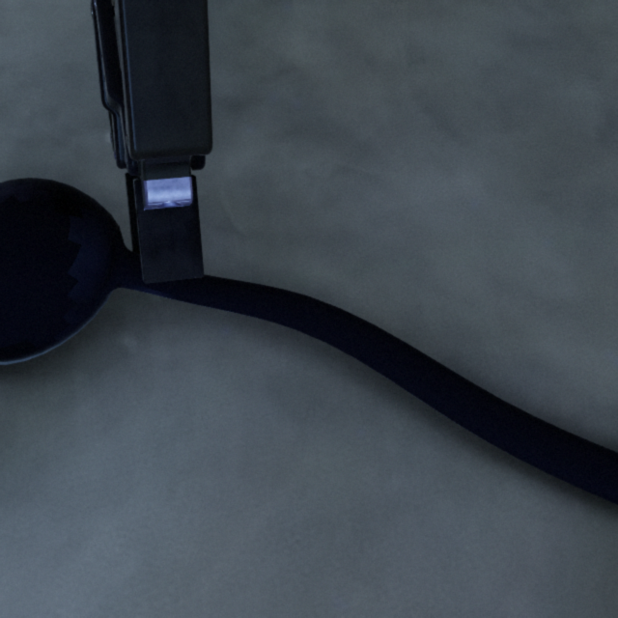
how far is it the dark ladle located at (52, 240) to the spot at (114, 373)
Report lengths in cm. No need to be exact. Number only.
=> 6
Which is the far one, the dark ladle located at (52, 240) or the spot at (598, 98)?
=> spot at (598, 98)
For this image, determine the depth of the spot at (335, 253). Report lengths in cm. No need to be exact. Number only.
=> 44
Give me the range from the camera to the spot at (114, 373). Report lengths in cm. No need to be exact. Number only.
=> 40
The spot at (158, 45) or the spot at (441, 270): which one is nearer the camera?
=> spot at (158, 45)
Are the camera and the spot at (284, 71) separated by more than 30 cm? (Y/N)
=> Y.
